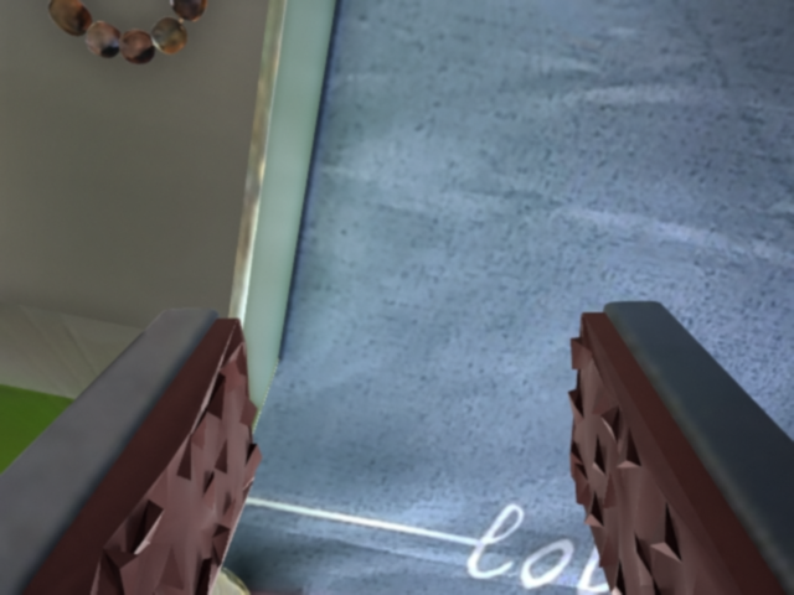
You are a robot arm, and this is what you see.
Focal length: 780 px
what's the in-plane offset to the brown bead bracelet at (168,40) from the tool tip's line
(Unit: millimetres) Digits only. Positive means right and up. -53, 30
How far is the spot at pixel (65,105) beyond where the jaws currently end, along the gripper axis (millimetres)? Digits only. 113
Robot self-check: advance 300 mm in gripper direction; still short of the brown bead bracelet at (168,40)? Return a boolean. False
